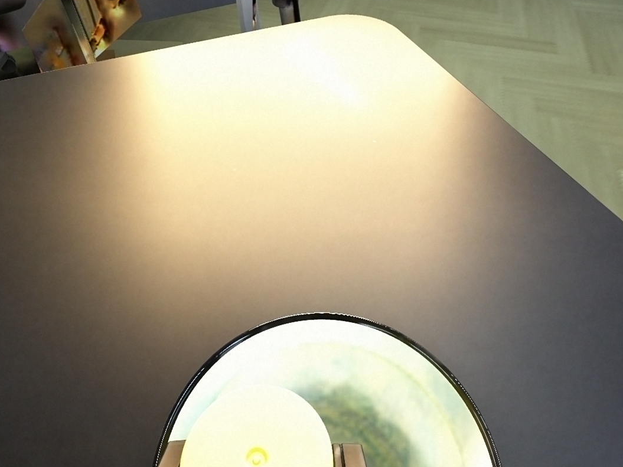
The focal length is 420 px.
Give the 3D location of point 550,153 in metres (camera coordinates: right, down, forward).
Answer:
(0.808, -0.269, 1.465)

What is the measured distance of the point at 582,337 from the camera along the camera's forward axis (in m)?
0.237

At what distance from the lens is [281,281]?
25.4 cm

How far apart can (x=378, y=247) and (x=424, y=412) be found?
0.452ft

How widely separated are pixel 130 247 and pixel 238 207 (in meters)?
0.074

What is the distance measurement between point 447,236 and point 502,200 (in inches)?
2.19

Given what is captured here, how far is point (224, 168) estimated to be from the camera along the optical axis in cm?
31.5

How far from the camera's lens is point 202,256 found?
26.4 cm

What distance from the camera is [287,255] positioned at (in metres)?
0.266

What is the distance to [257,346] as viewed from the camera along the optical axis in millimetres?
142

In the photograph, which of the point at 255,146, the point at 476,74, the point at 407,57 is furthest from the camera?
the point at 476,74

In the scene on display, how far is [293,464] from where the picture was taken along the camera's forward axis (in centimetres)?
8.1

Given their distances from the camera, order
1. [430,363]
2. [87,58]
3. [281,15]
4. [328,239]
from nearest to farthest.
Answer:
[430,363] → [328,239] → [281,15] → [87,58]

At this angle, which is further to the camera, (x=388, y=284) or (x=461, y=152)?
(x=461, y=152)

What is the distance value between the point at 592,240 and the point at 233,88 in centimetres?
30.3

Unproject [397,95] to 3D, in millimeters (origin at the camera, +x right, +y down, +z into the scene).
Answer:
(76, -122, 379)

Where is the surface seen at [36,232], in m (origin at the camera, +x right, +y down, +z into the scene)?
(-0.181, 0.000, 0.273)

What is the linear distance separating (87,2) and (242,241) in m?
1.524

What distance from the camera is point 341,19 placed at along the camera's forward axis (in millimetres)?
468

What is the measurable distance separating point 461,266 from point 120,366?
204 mm

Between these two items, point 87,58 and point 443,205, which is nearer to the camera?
point 443,205

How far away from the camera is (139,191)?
0.299 meters

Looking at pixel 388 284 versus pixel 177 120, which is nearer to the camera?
pixel 388 284
